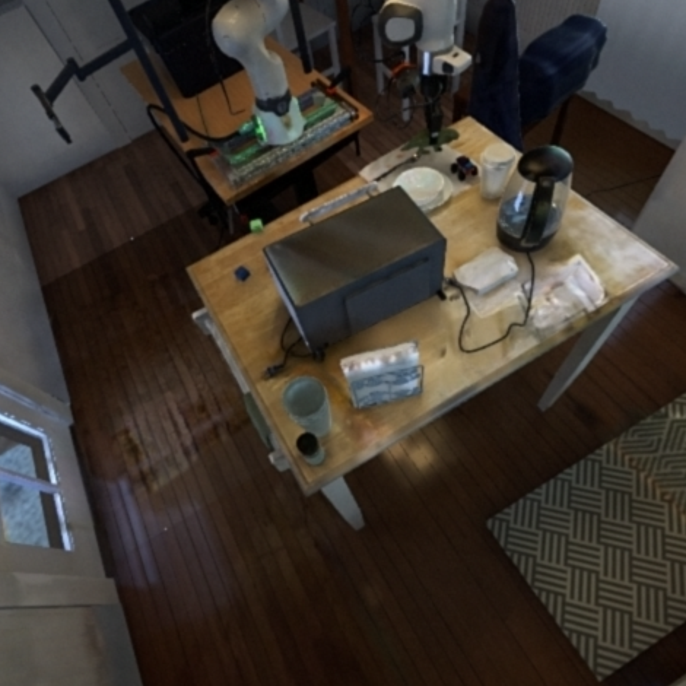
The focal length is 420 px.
For the chair at 532,91 and the glass electric kettle at 540,209, whose distance to the camera is larger? Answer in a sentence.
Answer:
Checking the chair at 532,91 against the glass electric kettle at 540,209, the farther from the camera turns out to be the chair.
Need to know the nearer one: the point at 612,473 or the dark grey toaster oven at 387,248. Answer in a sentence.
Answer:
From the camera's viewpoint, the closer of the point at 612,473 and the dark grey toaster oven at 387,248 is the dark grey toaster oven at 387,248.
How far away from the viewer does the point at 440,279 sit? Answer in a sentence.
Answer:
In camera coordinates, the point at 440,279 has a depth of 1039 mm.
Estimate how far from the lens the point at 62,626 is. Tell me briefly.
Answer:
The point at 62,626 is at a depth of 1313 mm.
Does the point at 508,370 or the point at 660,485 sit farther from the camera? Answer in a sentence.
Answer:
Of the point at 508,370 and the point at 660,485, the more distant from the viewpoint is the point at 660,485.
What's the range from the camera to the point at 459,384? Answer in a sentence.
Answer:
Seen from the camera, the point at 459,384 lies at a depth of 965 mm.
